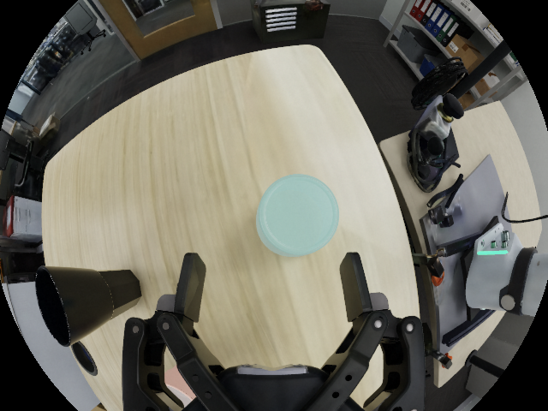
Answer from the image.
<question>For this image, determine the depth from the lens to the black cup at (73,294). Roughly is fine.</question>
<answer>Approximately 3 in.</answer>
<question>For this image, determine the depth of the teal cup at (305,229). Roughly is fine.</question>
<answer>Approximately 5 in.</answer>
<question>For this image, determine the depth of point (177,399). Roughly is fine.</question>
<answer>Approximately 2 in.</answer>
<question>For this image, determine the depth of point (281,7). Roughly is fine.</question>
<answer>Approximately 38 in.</answer>
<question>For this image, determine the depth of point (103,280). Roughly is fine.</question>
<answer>Approximately 5 in.</answer>
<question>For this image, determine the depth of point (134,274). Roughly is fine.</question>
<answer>Approximately 8 in.</answer>
